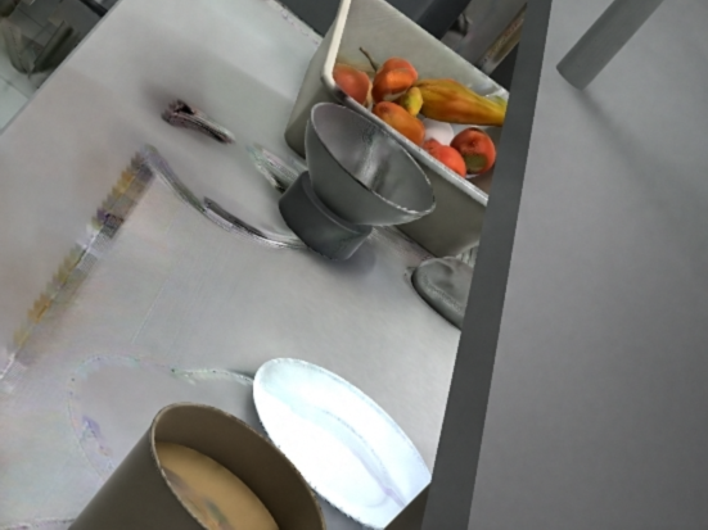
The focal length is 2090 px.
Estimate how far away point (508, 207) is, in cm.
105.8
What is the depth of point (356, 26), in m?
2.449
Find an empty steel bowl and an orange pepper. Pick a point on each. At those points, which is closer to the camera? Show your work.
Empty steel bowl: pixel (357, 185), depth ≈ 199.4 cm
Orange pepper: pixel (401, 75), depth ≈ 237.5 cm
Depths: 199.4 < 237.5
Closer: empty steel bowl
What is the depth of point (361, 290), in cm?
205.8
